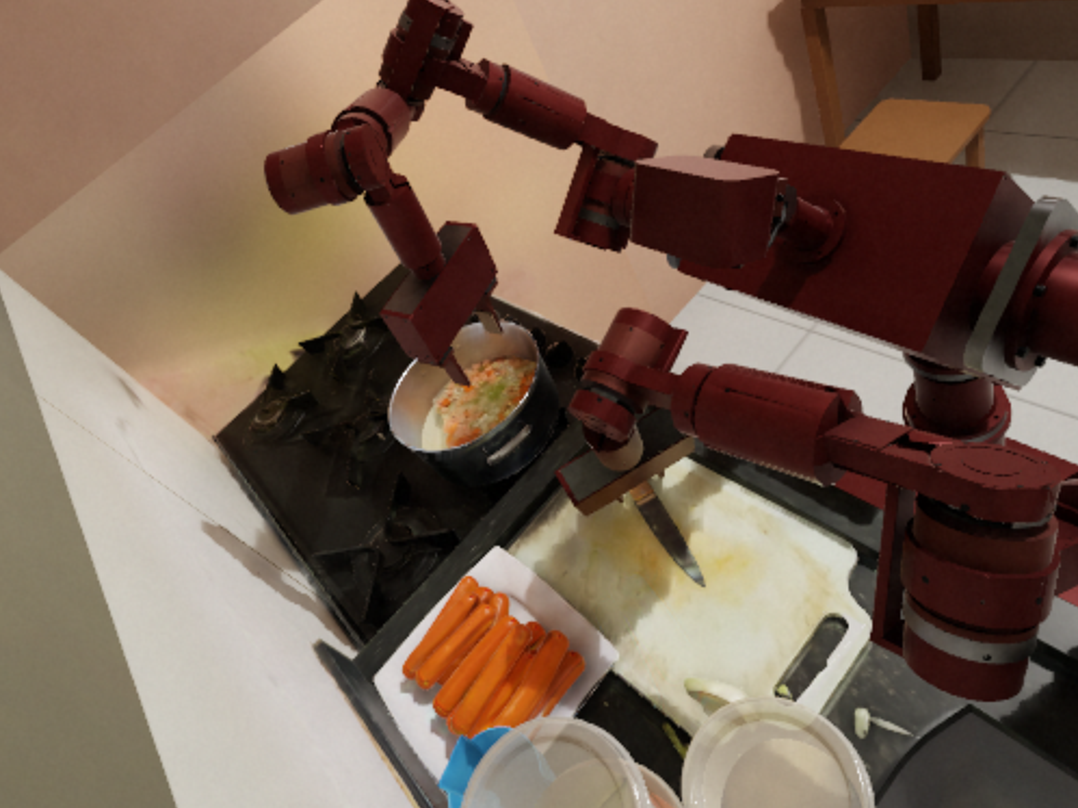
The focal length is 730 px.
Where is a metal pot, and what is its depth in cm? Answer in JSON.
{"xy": [518, 438], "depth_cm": 97.3}
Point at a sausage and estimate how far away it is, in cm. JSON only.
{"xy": [550, 648], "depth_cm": 75.6}
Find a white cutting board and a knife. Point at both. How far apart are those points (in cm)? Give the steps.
White cutting board: at (665, 609), depth ≈ 77.9 cm
Knife: at (648, 510), depth ≈ 86.3 cm
Offset in the image plane ≈ 9.1 cm
Depth offset = 86.3 − 77.9 = 8.4 cm
Total distance = √(offset in the image plane² + depth offset²) = √(9.1² + 8.4²) = 12.4 cm
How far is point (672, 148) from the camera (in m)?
2.251
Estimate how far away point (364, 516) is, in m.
1.219
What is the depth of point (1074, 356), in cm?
60.8
